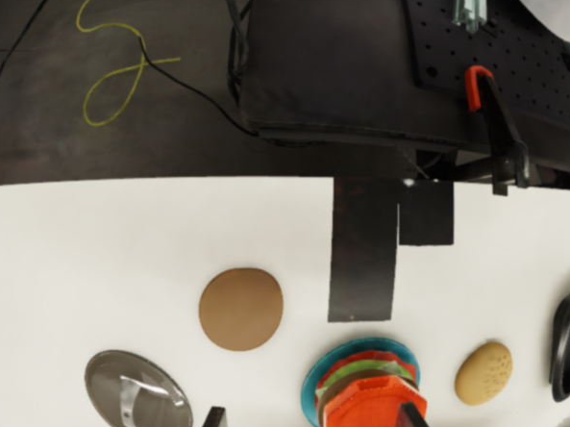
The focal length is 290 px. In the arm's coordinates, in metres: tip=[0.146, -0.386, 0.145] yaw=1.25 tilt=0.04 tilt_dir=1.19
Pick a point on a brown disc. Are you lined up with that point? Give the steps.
Brown disc: at (235, 296)
Going straight down, the gripper lands at: (302, 352)
Gap right in the image ≈ -0.048 m
Gap up in the image ≈ 0.046 m
Image right, in the arm's axes = (cos(yaw), sin(yaw)) = (cos(1.25), sin(1.25)) = (0.315, 0.949)
Image up, in the arm's axes = (-sin(yaw), cos(yaw)) = (-0.949, 0.315)
Move = gap right * image right + gap up * image up = -0.048 * (0.315, 0.949) + 0.046 * (-0.949, 0.315) = (-0.059, -0.031) m
Goal = tip + move = (0.146, -0.386) + (-0.059, -0.031) = (0.087, -0.417) m
Distance to move = sqrt((-0.059)^2 + (-0.031)^2) = 0.067 m
Lined up (within 0.02 m)? 0.067 >= 0.02, so no
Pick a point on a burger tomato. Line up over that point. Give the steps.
Burger tomato: at (375, 355)
Going straight down, the gripper lands at: (302, 352)
Gap right in the image ≈ 0.050 m
Gap up in the image ≈ 0.004 m
Image right, in the arm's axes = (cos(yaw), sin(yaw)) = (cos(1.25), sin(1.25)) = (0.315, 0.949)
Image up, in the arm's axes = (-sin(yaw), cos(yaw)) = (-0.949, 0.315)
Move = gap right * image right + gap up * image up = 0.050 * (0.315, 0.949) + 0.004 * (-0.949, 0.315) = (0.012, 0.049) m
Goal = tip + move = (0.146, -0.386) + (0.012, 0.049) = (0.158, -0.337) m
Distance to move = sqrt(0.012^2 + 0.049^2) = 0.050 m
Lined up already (within 0.02 m)? 0.050 >= 0.02, so no
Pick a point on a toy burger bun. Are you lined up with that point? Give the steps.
Toy burger bun: at (485, 370)
Going straight down, the gripper lands at: (302, 352)
Gap right in the image ≈ 0.160 m
Gap up in the image ≈ -0.033 m
Image right, in the arm's axes = (cos(yaw), sin(yaw)) = (cos(1.25), sin(1.25)) = (0.315, 0.949)
Image up, in the arm's axes = (-sin(yaw), cos(yaw)) = (-0.949, 0.315)
Move = gap right * image right + gap up * image up = 0.160 * (0.315, 0.949) + (-0.033) * (-0.949, 0.315) = (0.082, 0.141) m
Goal = tip + move = (0.146, -0.386) + (0.082, 0.141) = (0.228, -0.245) m
Distance to move = sqrt(0.082^2 + 0.141^2) = 0.163 m
Lined up (within 0.02 m)? 0.163 >= 0.02, so no
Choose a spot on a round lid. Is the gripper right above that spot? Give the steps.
Round lid: at (136, 395)
Going straight down, the gripper lands at: (302, 352)
Gap right in the image ≈ -0.139 m
Gap up in the image ≈ -0.049 m
Image right, in the arm's axes = (cos(yaw), sin(yaw)) = (cos(1.25), sin(1.25)) = (0.315, 0.949)
Image up, in the arm's axes = (-sin(yaw), cos(yaw)) = (-0.949, 0.315)
Move = gap right * image right + gap up * image up = -0.139 * (0.315, 0.949) + (-0.049) * (-0.949, 0.315) = (0.003, -0.147) m
Goal = tip + move = (0.146, -0.386) + (0.003, -0.147) = (0.149, -0.533) m
Distance to move = sqrt(0.003^2 + (-0.147)^2) = 0.147 m
Lined up (within 0.02 m)? 0.147 >= 0.02, so no
